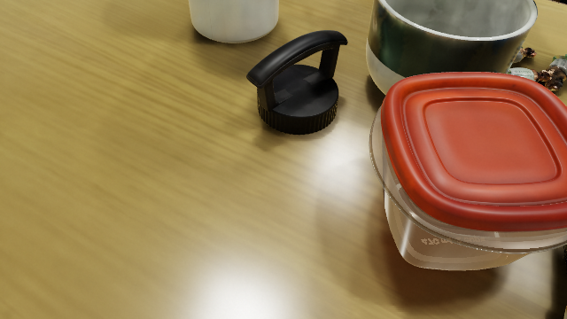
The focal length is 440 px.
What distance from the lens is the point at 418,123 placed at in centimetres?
25.3

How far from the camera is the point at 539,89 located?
0.888 feet

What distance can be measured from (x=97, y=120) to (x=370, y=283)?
25.2 cm

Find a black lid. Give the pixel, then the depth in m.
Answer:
(282, 102), 0.351 m

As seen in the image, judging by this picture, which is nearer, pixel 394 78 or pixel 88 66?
pixel 394 78

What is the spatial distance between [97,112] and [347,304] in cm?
25.5

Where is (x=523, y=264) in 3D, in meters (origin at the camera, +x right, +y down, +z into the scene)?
(0.156, 0.068, 0.287)

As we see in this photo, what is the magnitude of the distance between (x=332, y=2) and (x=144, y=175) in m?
0.300

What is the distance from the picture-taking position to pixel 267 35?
45.2 centimetres

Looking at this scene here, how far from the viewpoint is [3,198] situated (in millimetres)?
311

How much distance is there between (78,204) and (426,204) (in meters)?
0.234

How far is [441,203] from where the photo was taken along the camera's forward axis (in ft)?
0.696

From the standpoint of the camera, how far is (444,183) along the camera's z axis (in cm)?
22.5

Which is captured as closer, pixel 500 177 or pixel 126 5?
pixel 500 177

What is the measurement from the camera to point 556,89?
1.304ft

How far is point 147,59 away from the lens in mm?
420

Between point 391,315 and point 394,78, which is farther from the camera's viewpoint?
point 394,78

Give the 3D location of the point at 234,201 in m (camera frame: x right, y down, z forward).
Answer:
(-0.035, 0.030, 0.314)
